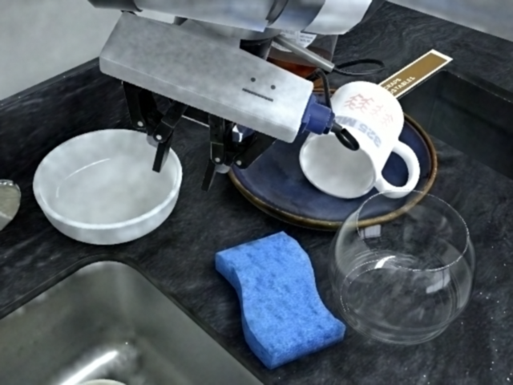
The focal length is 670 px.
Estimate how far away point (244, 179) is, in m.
0.693
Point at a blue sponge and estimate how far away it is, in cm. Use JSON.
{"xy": [293, 311], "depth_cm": 56.3}
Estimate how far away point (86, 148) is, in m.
0.683
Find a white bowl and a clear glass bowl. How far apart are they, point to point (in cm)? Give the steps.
White bowl: at (124, 198), depth ≈ 67.8 cm
Clear glass bowl: at (384, 293), depth ≈ 51.4 cm
Offset across the image ≈ 24.1 cm
Depth offset = 67.8 − 51.4 = 16.4 cm
Total distance = √(offset across the image² + depth offset²) = √(24.1² + 16.4²) = 29.2 cm
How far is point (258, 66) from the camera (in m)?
0.431
